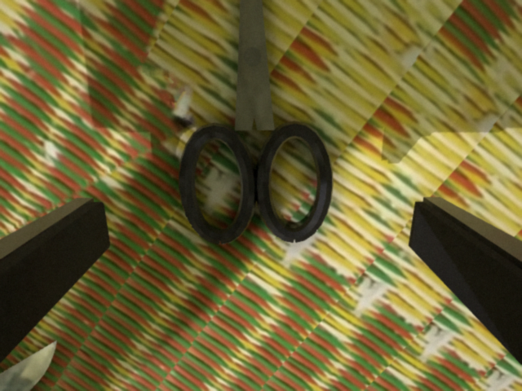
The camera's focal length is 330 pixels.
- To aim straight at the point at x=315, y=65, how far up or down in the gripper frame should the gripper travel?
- Up by 40 millimeters.
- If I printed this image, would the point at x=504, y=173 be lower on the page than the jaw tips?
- No.
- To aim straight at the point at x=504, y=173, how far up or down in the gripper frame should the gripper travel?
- Up by 2 millimeters.
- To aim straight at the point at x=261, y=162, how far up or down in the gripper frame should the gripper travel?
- Up by 7 millimeters.
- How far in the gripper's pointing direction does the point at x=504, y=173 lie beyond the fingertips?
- 43 millimeters.
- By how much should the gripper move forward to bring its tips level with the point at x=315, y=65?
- 46 millimeters.
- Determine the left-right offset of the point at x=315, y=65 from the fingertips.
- Right by 20 millimeters.
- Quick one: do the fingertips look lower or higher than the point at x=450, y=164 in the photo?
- Lower.
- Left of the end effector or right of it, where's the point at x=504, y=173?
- Right.
